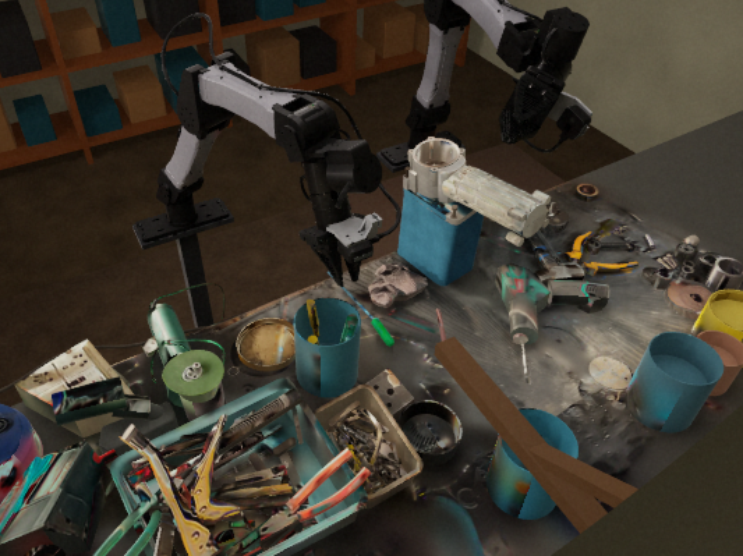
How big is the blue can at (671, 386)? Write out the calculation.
True size ≈ 15.8 cm
Edges: (651, 428), (696, 337)
Size in pixels = sqrt((696 - 651)^2 + (428 - 337)^2) = 102 px
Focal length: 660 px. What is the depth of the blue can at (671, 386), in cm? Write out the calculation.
Distance = focal length * true size / size in pixels = 660 * 15.8 / 102 = 102.2 cm
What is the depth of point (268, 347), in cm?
118.8
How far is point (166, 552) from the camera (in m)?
0.76
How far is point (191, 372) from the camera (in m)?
1.04
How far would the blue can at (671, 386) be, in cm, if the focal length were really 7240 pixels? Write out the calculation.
Distance = focal length * true size / size in pixels = 7240 * 15.8 / 102 = 1121.5 cm
